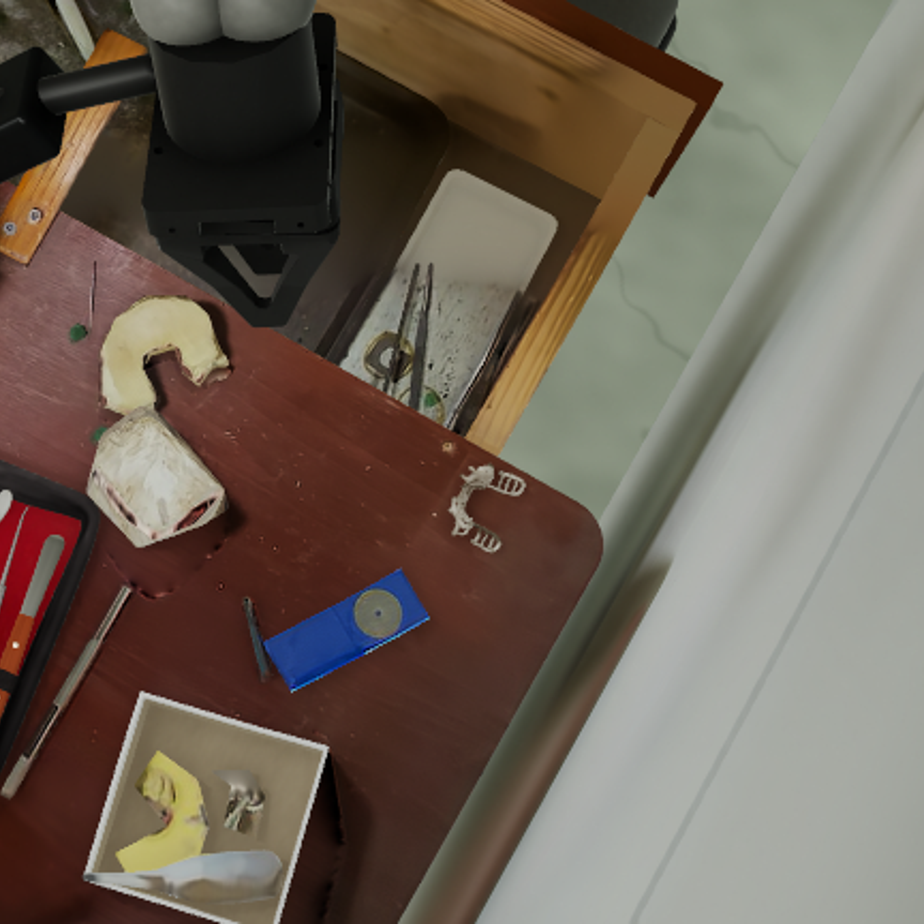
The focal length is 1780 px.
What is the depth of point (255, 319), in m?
0.707
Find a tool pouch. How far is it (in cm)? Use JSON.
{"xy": [54, 510], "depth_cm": 95.0}
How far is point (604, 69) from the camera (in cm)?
104.4
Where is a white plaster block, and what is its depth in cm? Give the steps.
Position in the image: (140, 499)
Endpoints: (106, 432), (188, 530)
Span in pixels = √((188 - 106)² + (530 - 432)²) = 128 px
Physical span ≈ 7.0 cm
Depth = focal length × physical span / span in pixels = 1780 × 7.0 / 128 = 97.3 cm
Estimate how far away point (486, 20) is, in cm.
105.3
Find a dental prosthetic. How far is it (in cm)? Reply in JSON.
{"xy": [471, 482], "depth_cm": 94.3}
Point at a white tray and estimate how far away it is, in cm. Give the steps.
Position in the image: (488, 240)
Endpoints: (396, 264), (506, 325)
Span in pixels = √((506 - 396)² + (325 - 264)²) = 126 px
Physical span ≈ 8.2 cm
Depth = focal length × physical span / span in pixels = 1780 × 8.2 / 126 = 115.8 cm
